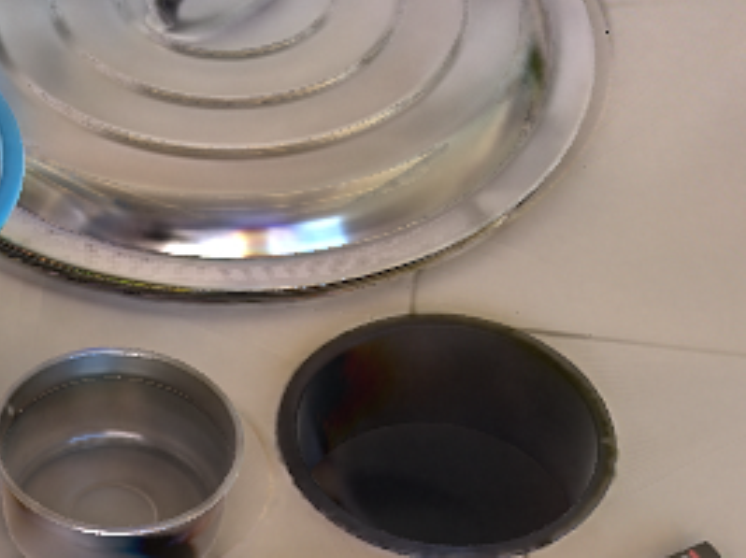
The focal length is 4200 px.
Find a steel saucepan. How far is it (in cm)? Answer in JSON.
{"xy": [54, 438], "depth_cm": 289.8}
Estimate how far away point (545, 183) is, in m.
3.187
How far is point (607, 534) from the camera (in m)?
2.919
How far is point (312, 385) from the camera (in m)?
3.029
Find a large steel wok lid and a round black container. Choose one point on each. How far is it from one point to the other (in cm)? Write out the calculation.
Large steel wok lid: at (208, 23), depth ~ 321.4 cm
Round black container: at (450, 396), depth ~ 311.0 cm
Offset in the image plane ~ 32.6 cm
Depth offset = 321.4 - 311.0 = 10.4 cm
Distance = sqrt(offset in the image plane**2 + depth offset**2) = sqrt(32.6**2 + 10.4**2) = 34.2 cm
